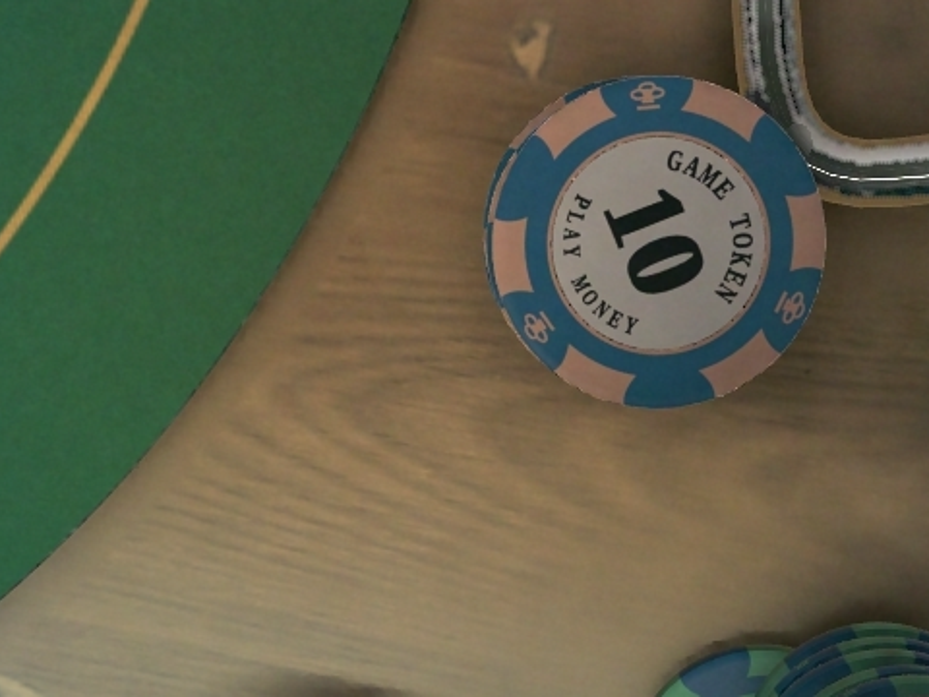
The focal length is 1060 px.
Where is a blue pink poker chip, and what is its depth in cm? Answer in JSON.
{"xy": [631, 268], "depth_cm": 12.7}
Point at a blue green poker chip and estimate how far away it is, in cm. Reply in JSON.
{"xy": [846, 636], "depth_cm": 15.5}
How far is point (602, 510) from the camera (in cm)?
16.3
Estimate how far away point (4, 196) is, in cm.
16.1
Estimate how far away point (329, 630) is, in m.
0.167
